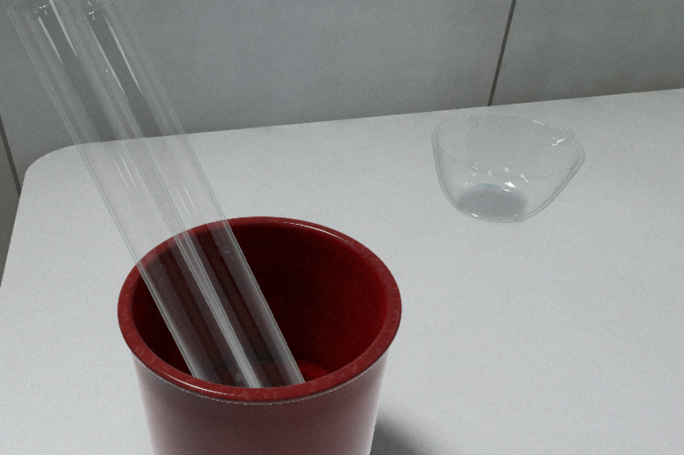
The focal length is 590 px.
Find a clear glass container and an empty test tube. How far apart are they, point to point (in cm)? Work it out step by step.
Clear glass container: pixel (522, 170), depth ≈ 38.9 cm
Empty test tube: pixel (79, 87), depth ≈ 15.2 cm
Gap across the image ≈ 21.8 cm
Depth gap = 38.9 - 15.2 = 23.7 cm
Total distance = √(gap across the image² + depth gap²) = √(21.8² + 23.7²) = 32.2 cm
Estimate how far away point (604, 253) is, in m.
0.34
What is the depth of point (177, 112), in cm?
45.8
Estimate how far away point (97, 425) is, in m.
0.24
